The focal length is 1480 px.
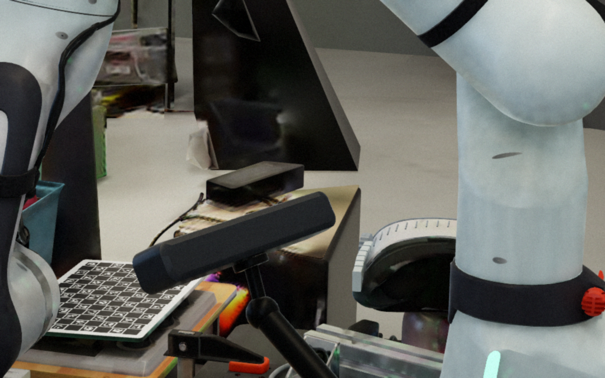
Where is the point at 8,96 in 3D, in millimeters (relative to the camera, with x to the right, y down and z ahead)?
(-224, -70, 1130)

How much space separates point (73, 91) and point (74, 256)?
1.076m

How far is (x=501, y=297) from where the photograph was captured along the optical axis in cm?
124.2

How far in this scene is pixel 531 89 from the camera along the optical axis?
3.692 feet

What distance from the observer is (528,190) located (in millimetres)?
1224

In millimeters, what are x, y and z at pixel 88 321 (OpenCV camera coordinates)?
(-279, 173, 1938)

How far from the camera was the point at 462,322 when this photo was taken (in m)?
1.278

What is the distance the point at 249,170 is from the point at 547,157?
179.1cm

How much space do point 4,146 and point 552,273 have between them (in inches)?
18.20

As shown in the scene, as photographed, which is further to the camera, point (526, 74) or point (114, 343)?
point (114, 343)

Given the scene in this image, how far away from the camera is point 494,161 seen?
124.8 cm

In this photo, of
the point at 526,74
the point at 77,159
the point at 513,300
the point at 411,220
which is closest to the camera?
the point at 526,74

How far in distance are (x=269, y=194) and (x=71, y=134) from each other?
853 mm

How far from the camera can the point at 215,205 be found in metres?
2.919

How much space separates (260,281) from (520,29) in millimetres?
283

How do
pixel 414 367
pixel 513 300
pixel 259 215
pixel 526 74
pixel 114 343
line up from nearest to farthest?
pixel 259 215
pixel 526 74
pixel 513 300
pixel 414 367
pixel 114 343

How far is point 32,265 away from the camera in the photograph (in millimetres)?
1240

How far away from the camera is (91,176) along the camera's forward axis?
7.165ft

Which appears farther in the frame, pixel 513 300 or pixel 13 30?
pixel 513 300

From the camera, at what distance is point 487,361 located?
4.089 feet

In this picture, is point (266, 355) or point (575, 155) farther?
point (266, 355)

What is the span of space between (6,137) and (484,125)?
406mm

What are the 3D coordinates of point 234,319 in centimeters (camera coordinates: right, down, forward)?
(-12.6, 24.1, 274.0)
